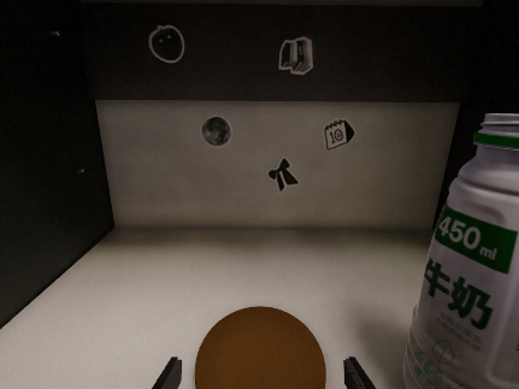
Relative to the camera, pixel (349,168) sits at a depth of 0.37 m.
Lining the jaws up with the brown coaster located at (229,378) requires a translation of 0.02 m to the left and 0.03 m down.
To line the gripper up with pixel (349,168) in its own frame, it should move 0.13 m to the right and 0.14 m up.
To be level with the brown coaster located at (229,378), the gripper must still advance 0.03 m.
